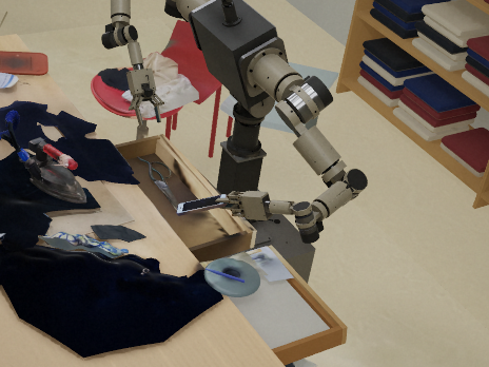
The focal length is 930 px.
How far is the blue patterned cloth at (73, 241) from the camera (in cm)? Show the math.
Physical span ≈ 25.7 cm
Edges: (41, 236), (128, 251)
Span in pixels = √((128 - 41)² + (251 - 236)²) = 88 px
Depth = focal length · physical span / span in pixels = 930 · 25.7 / 88 = 271.6 cm
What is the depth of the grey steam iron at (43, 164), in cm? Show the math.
Physical span ≈ 23.4 cm
Edges: (21, 150), (84, 191)
Span in pixels = √((84 - 21)² + (191 - 150)²) = 75 px
Depth = focal length · physical span / span in pixels = 930 · 23.4 / 75 = 290.2 cm
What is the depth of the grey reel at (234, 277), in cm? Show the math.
Physical span ≈ 17.0 cm
Edges: (204, 277), (260, 277)
Span in pixels = 260 - 204 = 56 px
Depth = focal length · physical span / span in pixels = 930 · 17.0 / 56 = 282.3 cm
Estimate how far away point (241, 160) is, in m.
3.56
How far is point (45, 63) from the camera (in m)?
3.65
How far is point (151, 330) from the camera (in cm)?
255.5
